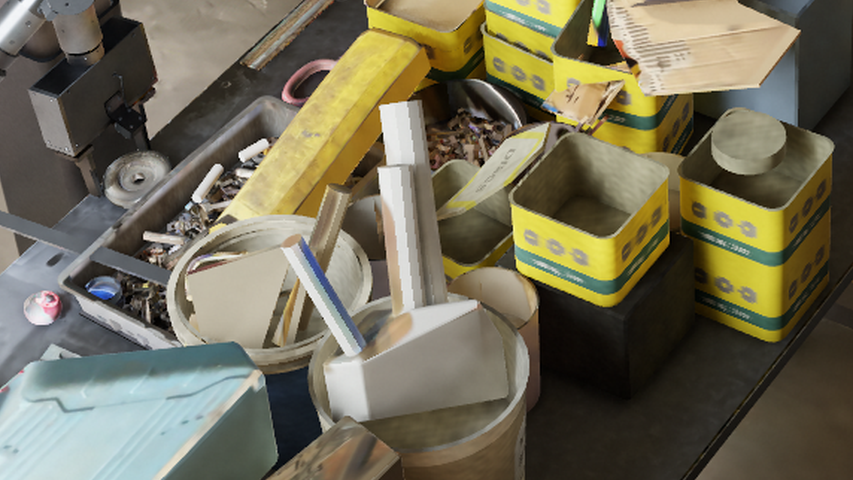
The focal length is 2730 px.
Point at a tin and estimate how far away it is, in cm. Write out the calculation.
Location: (577, 218)
Opposite edges: (514, 187), (666, 248)
Size in the image = sqrt((666 - 514)^2 + (248 - 187)^2) = 164 px
Real size: about 17.3 cm
Distance = focal length * real size / size in the image = 2730 * 17.3 / 164 = 288.0 cm
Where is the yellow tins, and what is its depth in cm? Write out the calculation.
Location: (738, 248)
Opposite edges: (749, 333), (756, 112)
Size in the image = sqrt((756 - 749)^2 + (333 - 112)^2) = 221 px
Real size: about 23.9 cm
Distance = focal length * real size / size in the image = 2730 * 23.9 / 221 = 295.2 cm
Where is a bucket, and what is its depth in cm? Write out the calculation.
Location: (469, 441)
Opposite edges: (309, 387), (494, 308)
Size in the image = sqrt((494 - 309)^2 + (387 - 308)^2) = 201 px
Real size: about 20.1 cm
Distance = focal length * real size / size in the image = 2730 * 20.1 / 201 = 273.0 cm
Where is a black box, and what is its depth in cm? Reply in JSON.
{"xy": [582, 328], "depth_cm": 279.1}
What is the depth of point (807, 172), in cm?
286.0
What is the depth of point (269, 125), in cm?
316.6
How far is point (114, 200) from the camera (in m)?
3.11
